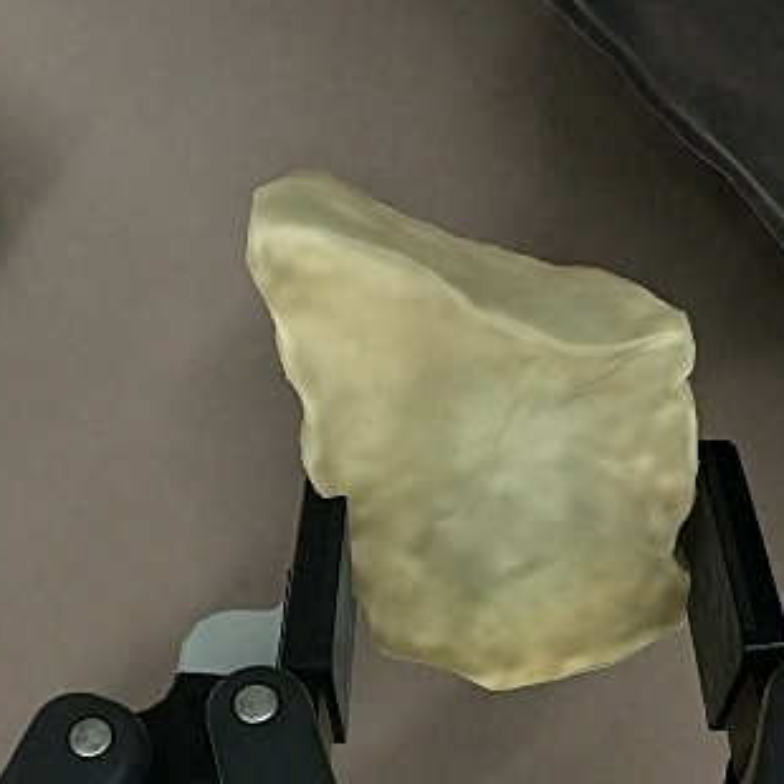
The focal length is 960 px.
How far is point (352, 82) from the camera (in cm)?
18.4
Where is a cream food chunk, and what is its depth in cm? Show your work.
Pixel: (504, 562)
Opposite edges: (303, 460), (695, 350)
Size in pixels = sqrt((695 - 303)^2 + (460 - 350)^2) = 407 px
Actual size: about 5.3 cm
Distance = focal length * actual size / size in pixels = 960 * 5.3 / 407 = 12.5 cm
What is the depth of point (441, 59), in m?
0.186
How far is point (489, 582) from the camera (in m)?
0.132
